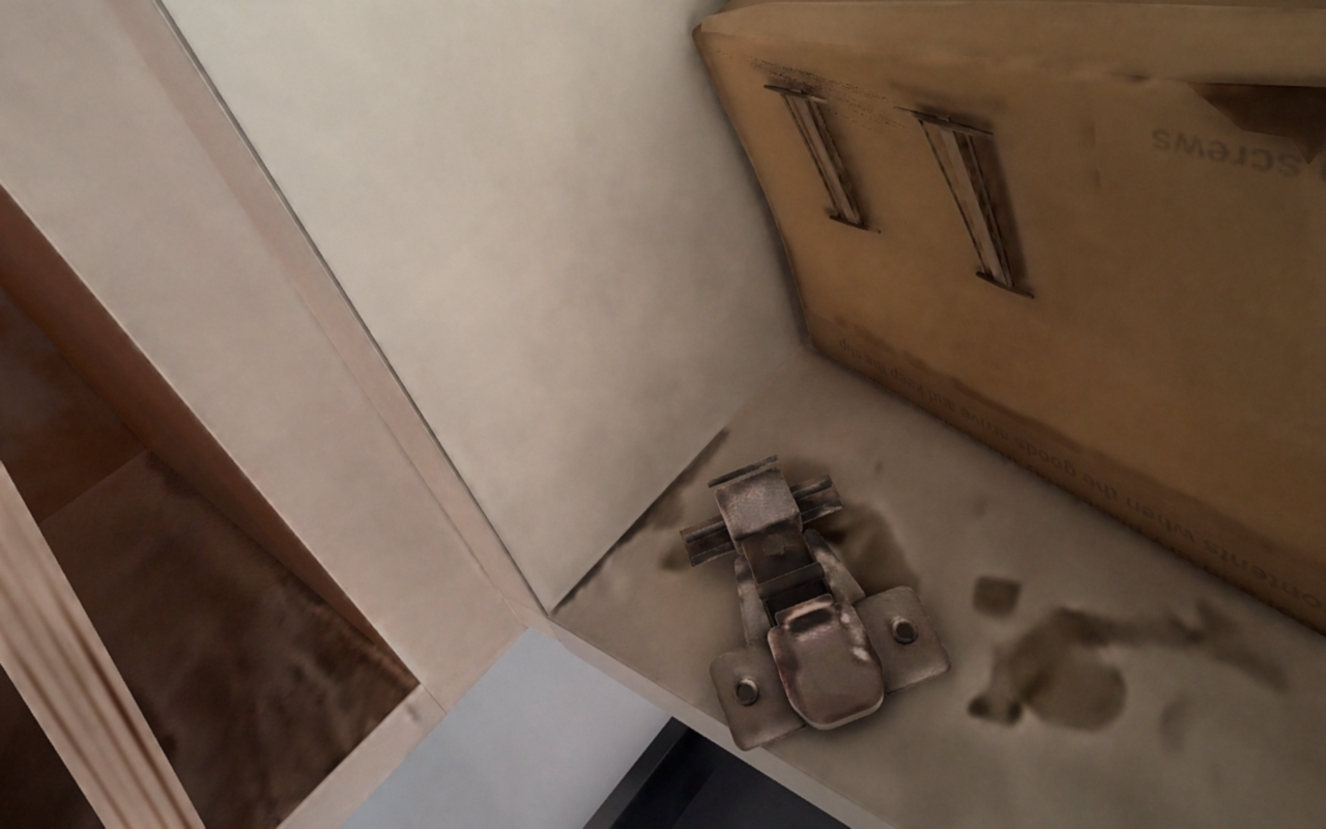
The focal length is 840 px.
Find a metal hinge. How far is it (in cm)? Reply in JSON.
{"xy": [794, 661], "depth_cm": 21.7}
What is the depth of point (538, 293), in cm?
24.3
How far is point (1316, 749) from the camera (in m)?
0.18
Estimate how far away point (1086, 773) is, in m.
0.19
